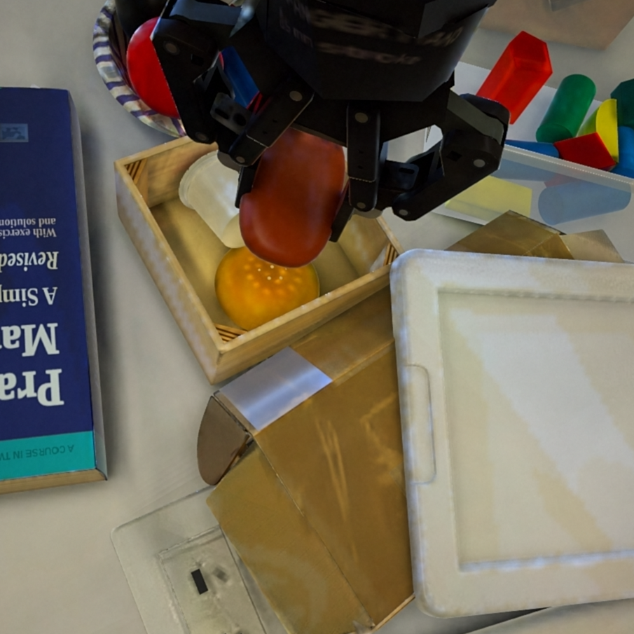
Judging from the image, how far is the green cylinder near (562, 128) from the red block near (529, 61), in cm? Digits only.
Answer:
6.0
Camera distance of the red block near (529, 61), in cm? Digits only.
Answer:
50.6
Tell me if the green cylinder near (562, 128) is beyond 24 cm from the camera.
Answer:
Yes
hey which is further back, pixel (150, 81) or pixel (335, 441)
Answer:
pixel (150, 81)
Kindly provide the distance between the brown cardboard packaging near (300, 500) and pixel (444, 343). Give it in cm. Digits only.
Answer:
12.4
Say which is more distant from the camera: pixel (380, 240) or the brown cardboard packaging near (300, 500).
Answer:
pixel (380, 240)
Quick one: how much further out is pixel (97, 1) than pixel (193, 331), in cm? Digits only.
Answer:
11.1
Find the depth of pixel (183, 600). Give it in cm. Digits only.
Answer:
37.8
